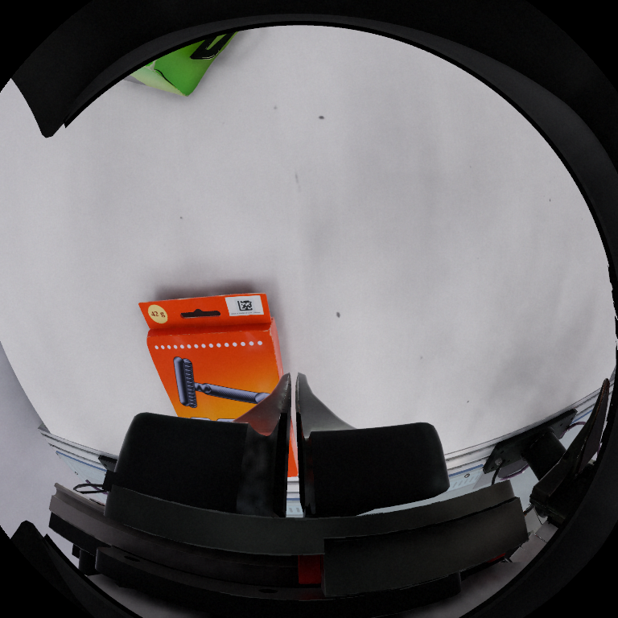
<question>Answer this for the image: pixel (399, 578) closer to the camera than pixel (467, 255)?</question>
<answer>Yes.</answer>
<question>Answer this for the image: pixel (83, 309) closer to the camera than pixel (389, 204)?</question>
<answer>No.</answer>
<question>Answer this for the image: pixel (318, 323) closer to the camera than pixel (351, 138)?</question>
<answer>No.</answer>
